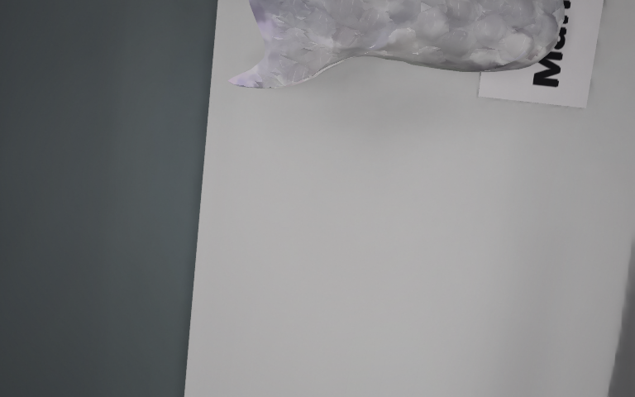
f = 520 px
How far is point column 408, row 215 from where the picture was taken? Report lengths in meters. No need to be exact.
The camera is 0.20 m from point column 408, row 215.
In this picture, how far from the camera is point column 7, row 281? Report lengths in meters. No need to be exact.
Roughly 1.10 m from the viewpoint.
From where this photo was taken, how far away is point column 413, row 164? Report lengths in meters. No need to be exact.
Point column 413, row 164 sits about 0.20 m away.
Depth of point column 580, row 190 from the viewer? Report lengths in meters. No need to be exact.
The camera is 0.19 m from point column 580, row 190.
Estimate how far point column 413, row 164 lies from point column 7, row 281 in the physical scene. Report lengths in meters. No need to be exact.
Roughly 1.15 m in a straight line.
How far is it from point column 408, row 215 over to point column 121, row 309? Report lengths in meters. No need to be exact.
roughly 1.00 m
